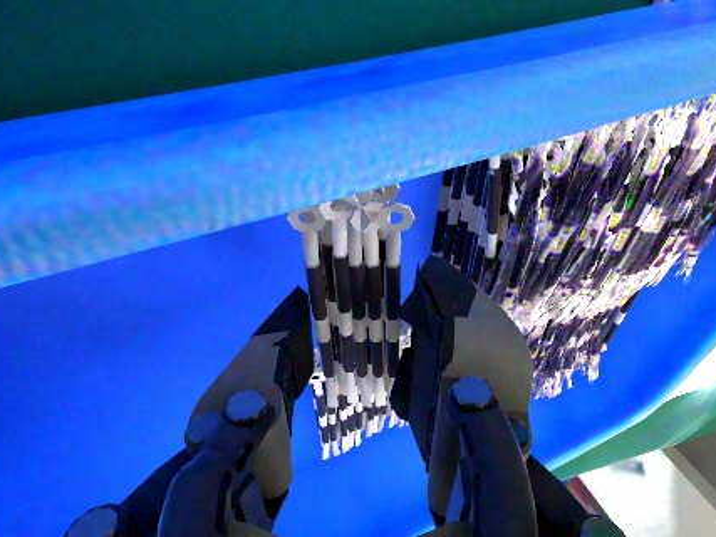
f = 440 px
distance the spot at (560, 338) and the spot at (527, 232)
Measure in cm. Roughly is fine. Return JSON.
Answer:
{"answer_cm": 14}
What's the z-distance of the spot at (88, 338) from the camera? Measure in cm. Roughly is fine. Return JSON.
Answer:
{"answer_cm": 15}
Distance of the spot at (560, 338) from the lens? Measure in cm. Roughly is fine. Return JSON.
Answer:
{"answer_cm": 25}
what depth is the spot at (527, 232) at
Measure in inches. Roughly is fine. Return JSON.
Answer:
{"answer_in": 6}
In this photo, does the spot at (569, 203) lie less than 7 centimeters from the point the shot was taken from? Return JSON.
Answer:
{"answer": false}
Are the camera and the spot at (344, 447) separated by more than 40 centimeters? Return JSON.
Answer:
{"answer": false}
